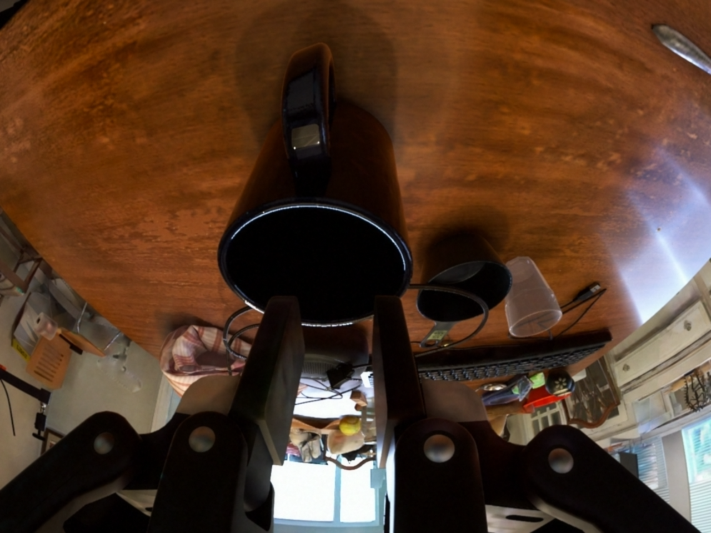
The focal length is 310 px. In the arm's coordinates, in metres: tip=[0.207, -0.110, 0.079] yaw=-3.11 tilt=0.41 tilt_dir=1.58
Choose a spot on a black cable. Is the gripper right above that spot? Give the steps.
Black cable: pixel (435, 286)
Going straight down, the gripper lands at: (348, 115)
Offset right in the picture ~ 0.064 m
Offset up in the picture ~ -0.114 m
Picture right, in the arm's axes = (cos(yaw), sin(yaw)) = (cos(-3.11), sin(-3.11)) = (-1.000, -0.032)
Picture up, in the arm's axes = (-sin(yaw), cos(yaw)) = (0.032, -1.000)
Move = offset right * picture right + offset up * picture up = 0.064 * (-1.000, -0.032) + (-0.114) * (0.032, -1.000) = (-0.068, 0.112) m
New position = tip + move = (0.207, -0.110) + (-0.068, 0.112) = (0.139, 0.002) m
Length of the move = sqrt((-0.068)**2 + 0.112**2) = 0.131 m
Lined up (within 0.02 m)? 0.131 >= 0.02, so no
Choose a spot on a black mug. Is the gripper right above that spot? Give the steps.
Black mug: pixel (336, 252)
Going straight down, the gripper lands at: (348, 115)
Offset right in the picture ~ -0.007 m
Offset up in the picture ~ -0.067 m
Picture right, in the arm's axes = (cos(yaw), sin(yaw)) = (cos(-3.11), sin(-3.11)) = (-1.000, -0.032)
Picture up, in the arm's axes = (-sin(yaw), cos(yaw)) = (0.032, -1.000)
Move = offset right * picture right + offset up * picture up = -0.007 * (-1.000, -0.032) + (-0.067) * (0.032, -1.000) = (0.005, 0.067) m
New position = tip + move = (0.207, -0.110) + (0.005, 0.067) = (0.212, -0.043) m
Length of the move = sqrt(0.005**2 + 0.067**2) = 0.067 m
Lined up (within 0.02 m)? 0.067 >= 0.02, so no
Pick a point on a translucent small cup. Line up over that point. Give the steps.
Translucent small cup: pixel (524, 305)
Going straight down, the gripper lands at: (348, 115)
Offset right in the picture ~ 0.143 m
Offset up in the picture ~ -0.126 m
Picture right, in the arm's axes = (cos(yaw), sin(yaw)) = (cos(-3.11), sin(-3.11)) = (-1.000, -0.032)
Picture up, in the arm's axes = (-sin(yaw), cos(yaw)) = (0.032, -1.000)
Move = offset right * picture right + offset up * picture up = 0.143 * (-1.000, -0.032) + (-0.126) * (0.032, -1.000) = (-0.147, 0.121) m
New position = tip + move = (0.207, -0.110) + (-0.147, 0.121) = (0.060, 0.011) m
Length of the move = sqrt((-0.147)**2 + 0.121**2) = 0.190 m
Lined up before moving (within 0.02 m)? 0.190 >= 0.02, so no
